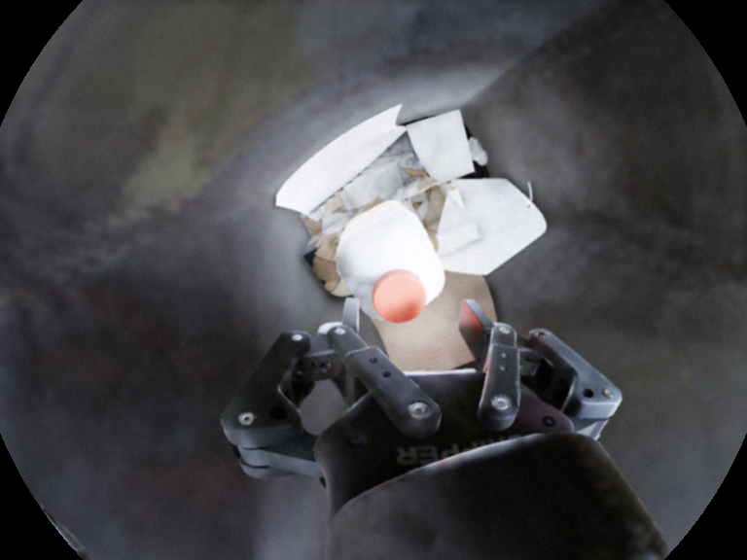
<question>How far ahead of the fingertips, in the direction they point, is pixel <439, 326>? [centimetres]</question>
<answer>6 centimetres</answer>
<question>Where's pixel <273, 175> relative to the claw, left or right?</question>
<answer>left</answer>
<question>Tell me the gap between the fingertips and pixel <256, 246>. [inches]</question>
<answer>7 inches</answer>
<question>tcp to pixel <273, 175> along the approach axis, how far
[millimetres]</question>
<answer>140 millimetres</answer>
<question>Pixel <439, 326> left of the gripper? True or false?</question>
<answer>false</answer>
